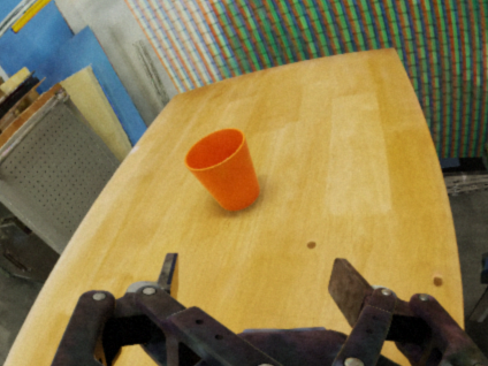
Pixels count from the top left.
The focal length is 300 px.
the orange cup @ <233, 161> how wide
67 millimetres
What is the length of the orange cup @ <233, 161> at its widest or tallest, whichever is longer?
102 millimetres
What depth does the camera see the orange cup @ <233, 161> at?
317 millimetres
